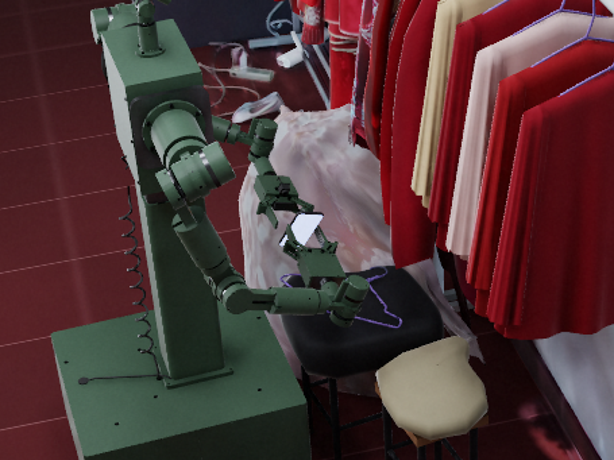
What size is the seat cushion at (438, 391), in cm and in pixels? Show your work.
True size ≈ 23.9 cm
Edges: (387, 410), (478, 377)
Size in the image = √((478 - 387)² + (410 - 377)²) = 97 px
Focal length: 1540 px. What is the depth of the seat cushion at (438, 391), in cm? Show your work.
Depth = focal length × true size / size in the image = 1540 × 23.9 / 97 = 379.4 cm
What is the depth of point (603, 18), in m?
3.081
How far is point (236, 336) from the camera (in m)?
4.124
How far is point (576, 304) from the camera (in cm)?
305.6
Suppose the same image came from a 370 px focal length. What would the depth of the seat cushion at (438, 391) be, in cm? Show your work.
Depth = focal length × true size / size in the image = 370 × 23.9 / 97 = 91.2 cm
